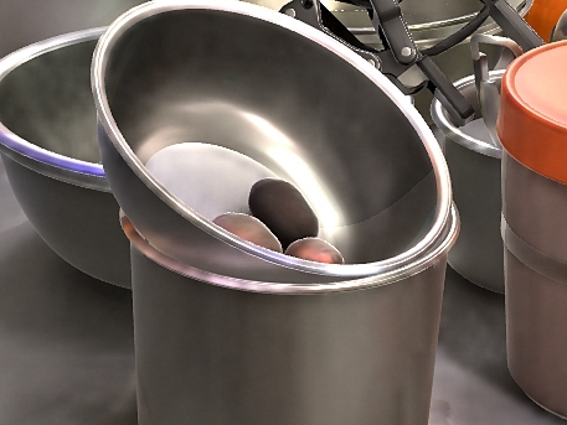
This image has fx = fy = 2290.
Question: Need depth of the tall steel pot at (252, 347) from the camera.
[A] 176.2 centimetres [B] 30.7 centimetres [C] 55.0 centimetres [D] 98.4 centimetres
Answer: [D]

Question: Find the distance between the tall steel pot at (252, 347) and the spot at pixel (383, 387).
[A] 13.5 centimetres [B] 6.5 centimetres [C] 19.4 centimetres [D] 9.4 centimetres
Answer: [B]

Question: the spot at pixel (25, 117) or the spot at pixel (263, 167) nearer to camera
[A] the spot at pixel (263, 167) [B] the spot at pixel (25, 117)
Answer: [A]

